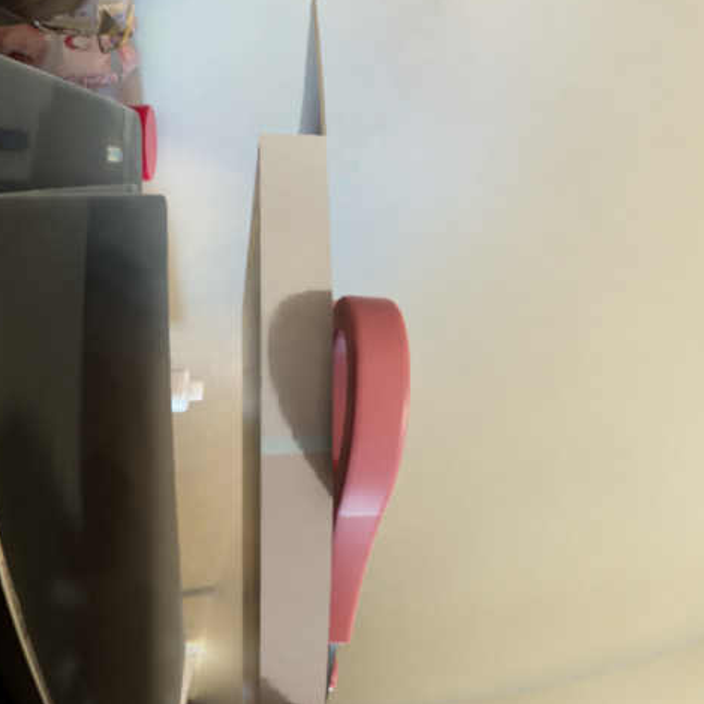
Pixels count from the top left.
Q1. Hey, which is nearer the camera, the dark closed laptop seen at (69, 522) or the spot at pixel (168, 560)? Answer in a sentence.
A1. Of the dark closed laptop seen at (69, 522) and the spot at pixel (168, 560), the one in front from the camera's view is the dark closed laptop seen at (69, 522).

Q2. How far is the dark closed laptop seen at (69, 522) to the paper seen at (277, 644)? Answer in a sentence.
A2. The 3D distance between the dark closed laptop seen at (69, 522) and the paper seen at (277, 644) comes to 2.3 inches.

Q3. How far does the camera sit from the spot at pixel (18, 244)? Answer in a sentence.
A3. From where the picture was taken, the spot at pixel (18, 244) is about 3.4 inches away.

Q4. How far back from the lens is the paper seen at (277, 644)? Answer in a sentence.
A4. From where the picture was taken, the paper seen at (277, 644) is about 4.0 inches away.

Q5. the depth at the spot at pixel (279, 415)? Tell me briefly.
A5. The depth of the spot at pixel (279, 415) is 4.2 inches.

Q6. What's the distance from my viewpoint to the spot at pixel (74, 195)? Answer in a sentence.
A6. The spot at pixel (74, 195) is at a depth of 4.7 inches.

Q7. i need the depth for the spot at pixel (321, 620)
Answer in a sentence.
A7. Measured from the camera, the spot at pixel (321, 620) is 4.1 inches away.

